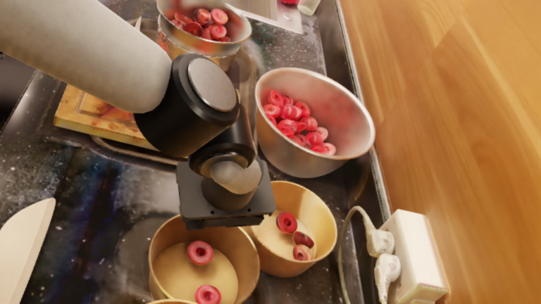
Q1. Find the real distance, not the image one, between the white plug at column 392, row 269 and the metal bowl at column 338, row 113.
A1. ~376 millimetres

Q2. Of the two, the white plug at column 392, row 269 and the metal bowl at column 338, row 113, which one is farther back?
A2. the metal bowl

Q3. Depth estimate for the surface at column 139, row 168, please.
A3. ~714 millimetres

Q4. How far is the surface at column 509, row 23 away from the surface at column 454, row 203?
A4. ~228 millimetres

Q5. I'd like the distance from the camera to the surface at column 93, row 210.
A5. ~637 millimetres

